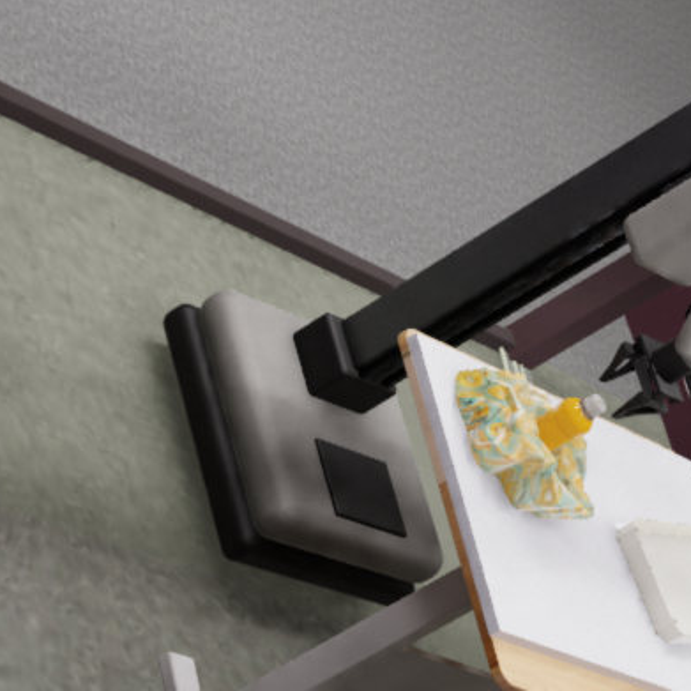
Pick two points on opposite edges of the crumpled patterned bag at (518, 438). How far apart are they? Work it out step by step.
Physical size ≈ 29.3 cm
Endpoints: (461, 371), (588, 519)
Apparent size = √((588 − 461)² + (519 − 371)²) = 195 px
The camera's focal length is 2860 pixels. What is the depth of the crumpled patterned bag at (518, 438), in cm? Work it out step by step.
Depth = focal length × physical size ÷ apparent size = 2860 × 29.3 ÷ 195 = 429.7 cm
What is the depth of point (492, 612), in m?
4.050
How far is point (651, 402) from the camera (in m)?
4.203
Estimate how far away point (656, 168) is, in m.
4.639
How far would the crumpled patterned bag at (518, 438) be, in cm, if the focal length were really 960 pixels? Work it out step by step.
Depth = focal length × physical size ÷ apparent size = 960 × 29.3 ÷ 195 = 144.2 cm
